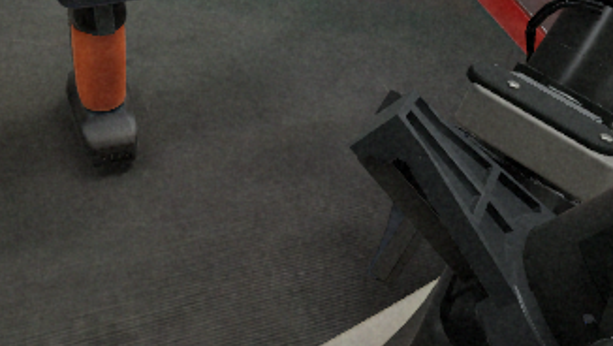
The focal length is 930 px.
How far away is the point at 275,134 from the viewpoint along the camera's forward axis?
62.5 centimetres

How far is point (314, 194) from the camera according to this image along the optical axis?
0.597 m

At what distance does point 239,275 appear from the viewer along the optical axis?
1.811 feet

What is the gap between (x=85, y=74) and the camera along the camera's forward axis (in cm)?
55.0

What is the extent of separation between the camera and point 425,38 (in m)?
0.704

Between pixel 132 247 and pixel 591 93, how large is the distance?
10.52 inches

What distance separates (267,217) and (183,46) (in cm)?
16.0

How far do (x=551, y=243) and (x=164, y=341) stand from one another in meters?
0.296

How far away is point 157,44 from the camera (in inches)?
26.20

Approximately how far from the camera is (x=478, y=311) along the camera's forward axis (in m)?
0.269

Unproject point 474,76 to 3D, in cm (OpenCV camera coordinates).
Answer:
(7.4, -4.4, 42.7)

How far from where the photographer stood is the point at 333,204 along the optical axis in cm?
59.5

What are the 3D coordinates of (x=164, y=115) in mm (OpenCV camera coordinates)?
(-96, -38, 623)

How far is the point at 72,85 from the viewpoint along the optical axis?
59.0 centimetres

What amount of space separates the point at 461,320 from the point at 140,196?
1.097 feet

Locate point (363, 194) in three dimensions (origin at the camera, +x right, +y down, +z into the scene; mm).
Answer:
(35, 13, 603)
